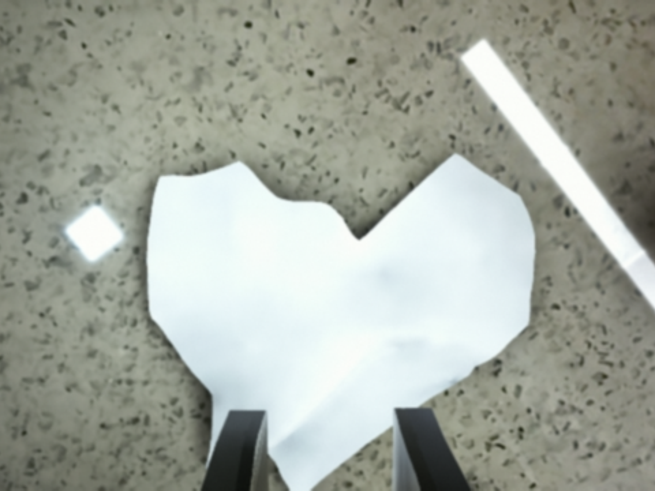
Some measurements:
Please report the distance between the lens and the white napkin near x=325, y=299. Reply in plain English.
The camera sees the white napkin near x=325, y=299 at a depth of 0.185 meters.
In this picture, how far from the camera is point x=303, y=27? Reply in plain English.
Point x=303, y=27 is at a depth of 0.189 meters.
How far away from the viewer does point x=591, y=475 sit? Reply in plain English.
The estimated depth of point x=591, y=475 from the camera is 0.206 meters.
